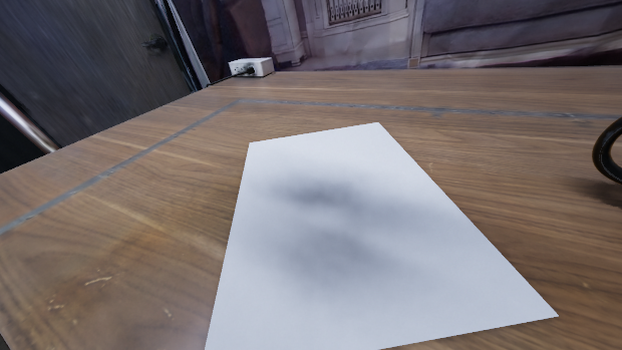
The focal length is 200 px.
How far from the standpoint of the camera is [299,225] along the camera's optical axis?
19.0 cm

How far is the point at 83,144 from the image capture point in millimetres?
403

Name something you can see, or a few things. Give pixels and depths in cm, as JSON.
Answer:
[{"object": "white paper", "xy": [307, 280], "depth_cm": 15.0}, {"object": "black mug", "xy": [600, 158], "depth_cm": 16.3}, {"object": "white power strip", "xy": [267, 69], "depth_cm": 68.5}]

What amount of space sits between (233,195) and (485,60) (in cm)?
64.6

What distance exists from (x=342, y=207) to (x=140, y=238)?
20.8cm

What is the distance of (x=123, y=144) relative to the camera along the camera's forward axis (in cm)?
38.2

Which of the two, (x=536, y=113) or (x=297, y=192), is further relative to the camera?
(x=536, y=113)

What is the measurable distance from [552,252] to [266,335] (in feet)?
0.705

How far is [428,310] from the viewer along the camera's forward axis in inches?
5.05

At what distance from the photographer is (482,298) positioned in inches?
5.14

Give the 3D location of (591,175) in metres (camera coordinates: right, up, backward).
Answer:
(0.281, 0.000, -0.205)

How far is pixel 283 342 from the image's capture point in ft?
0.403

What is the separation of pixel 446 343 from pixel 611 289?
4.58 inches

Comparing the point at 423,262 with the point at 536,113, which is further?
the point at 536,113

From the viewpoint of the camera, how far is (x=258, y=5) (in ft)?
2.024

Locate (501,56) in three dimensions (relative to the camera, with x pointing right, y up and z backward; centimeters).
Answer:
(44.2, 27.5, -47.7)

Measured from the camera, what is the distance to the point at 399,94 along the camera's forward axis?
42.8 centimetres

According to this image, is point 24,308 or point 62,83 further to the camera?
point 62,83
